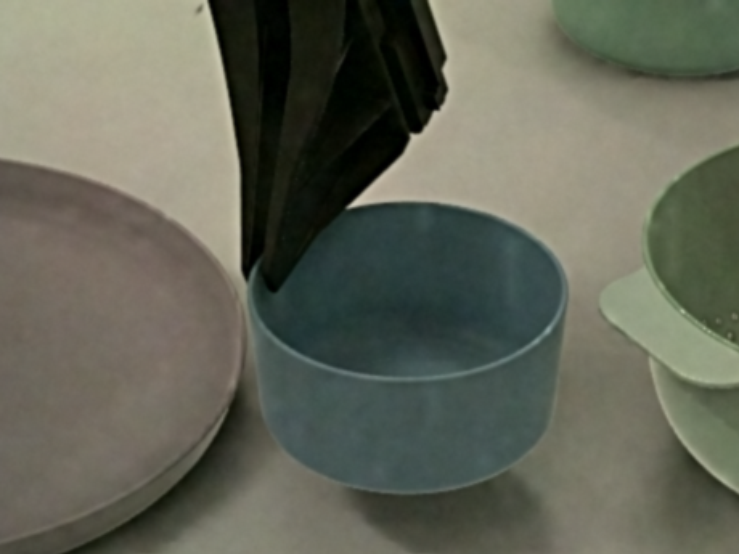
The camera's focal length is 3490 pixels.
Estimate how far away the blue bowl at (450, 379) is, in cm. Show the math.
True size ≈ 10.7 cm
Opposite edges: (253, 346), (561, 346)
Size in the image = 561 - 253 = 308 px
Depth = focal length * true size / size in the image = 3490 * 10.7 / 308 = 121.2 cm
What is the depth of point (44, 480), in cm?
127.2
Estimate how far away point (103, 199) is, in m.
1.40
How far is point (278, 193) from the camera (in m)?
1.23
